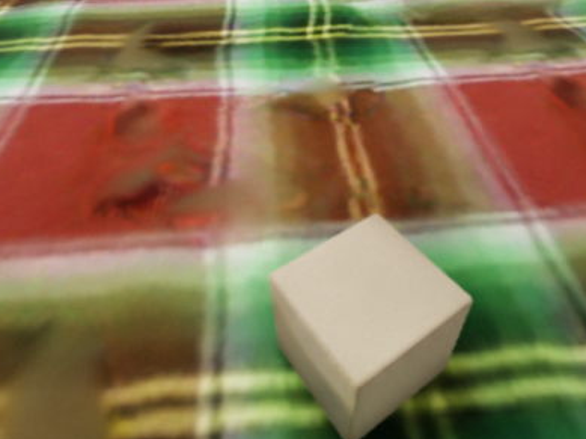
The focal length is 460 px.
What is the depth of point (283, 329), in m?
0.088
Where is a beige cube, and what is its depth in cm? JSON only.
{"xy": [342, 299], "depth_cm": 7.7}
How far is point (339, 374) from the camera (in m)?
0.070
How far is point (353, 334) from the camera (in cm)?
7.3
